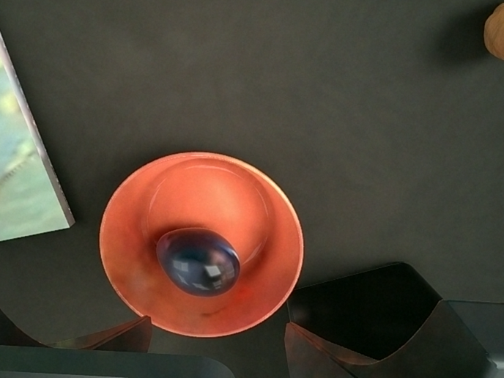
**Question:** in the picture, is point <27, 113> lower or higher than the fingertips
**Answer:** Higher.

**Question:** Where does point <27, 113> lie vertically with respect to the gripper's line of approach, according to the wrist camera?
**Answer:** 70 mm up.

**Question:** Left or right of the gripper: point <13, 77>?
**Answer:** Left.

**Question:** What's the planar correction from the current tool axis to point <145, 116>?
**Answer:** 53 mm left; 68 mm up.

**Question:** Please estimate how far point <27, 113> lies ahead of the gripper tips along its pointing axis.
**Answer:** 102 mm.

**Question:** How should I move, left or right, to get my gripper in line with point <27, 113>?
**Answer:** Left.

